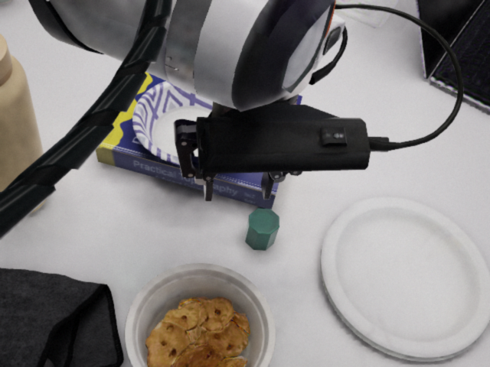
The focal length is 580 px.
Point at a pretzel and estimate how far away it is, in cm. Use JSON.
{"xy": [172, 345], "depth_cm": 61.3}
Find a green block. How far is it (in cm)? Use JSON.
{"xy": [258, 222], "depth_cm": 71.0}
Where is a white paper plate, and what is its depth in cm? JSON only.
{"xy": [432, 309], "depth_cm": 71.5}
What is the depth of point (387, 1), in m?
1.093
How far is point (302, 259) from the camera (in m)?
0.734
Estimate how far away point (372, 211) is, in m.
0.777
